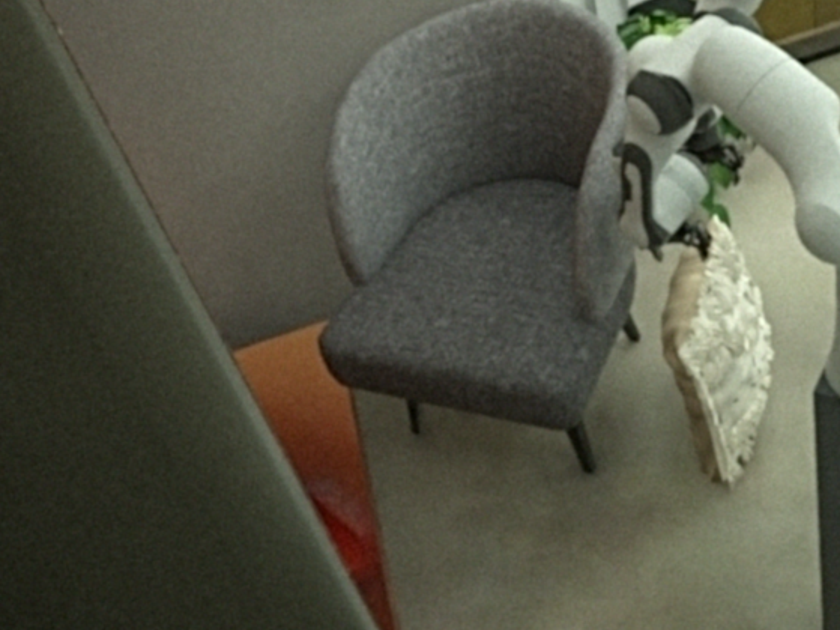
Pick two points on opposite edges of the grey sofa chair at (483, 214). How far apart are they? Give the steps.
True size ≈ 93.3 cm
Edges: (476, 414), (491, 0)
Size in pixels = √((491 − 476)² + (414 − 0)²) = 414 px
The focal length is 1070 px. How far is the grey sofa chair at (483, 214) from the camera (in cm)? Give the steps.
Depth = focal length × true size / size in pixels = 1070 × 93.3 / 414 = 241.1 cm
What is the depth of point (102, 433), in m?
1.321
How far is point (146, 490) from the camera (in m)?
1.395
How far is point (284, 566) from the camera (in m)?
1.570
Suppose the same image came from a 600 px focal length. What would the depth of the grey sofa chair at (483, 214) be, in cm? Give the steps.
Depth = focal length × true size / size in pixels = 600 × 93.3 / 414 = 135.2 cm
